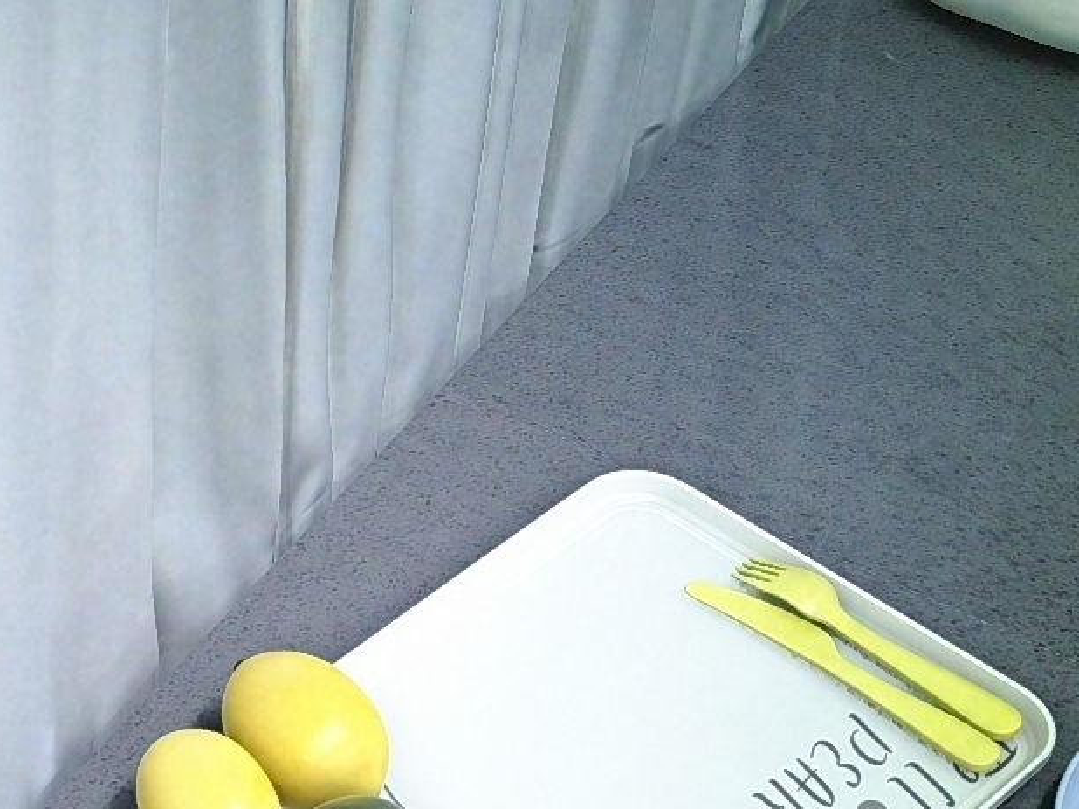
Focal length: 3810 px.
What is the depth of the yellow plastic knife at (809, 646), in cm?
182.6
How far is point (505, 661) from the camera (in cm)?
173.8
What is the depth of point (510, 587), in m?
1.78
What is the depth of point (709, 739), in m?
1.71
